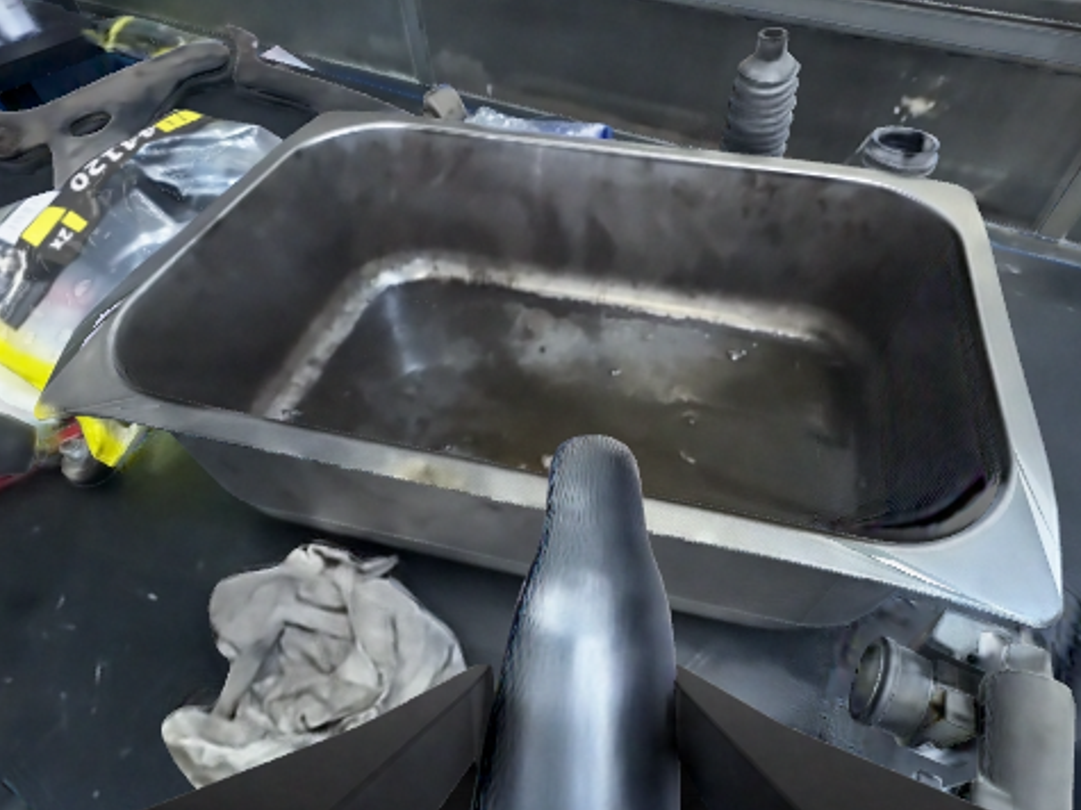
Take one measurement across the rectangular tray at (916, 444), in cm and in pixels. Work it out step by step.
Real size ~ 49.8 cm
Edges: (91, 310), (1037, 419)
Size in pixels = sqrt((1037 - 91)**2 + (419 - 310)**2) = 952 px
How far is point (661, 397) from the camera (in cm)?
47.2
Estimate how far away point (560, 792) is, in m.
0.066
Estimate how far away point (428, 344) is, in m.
0.511
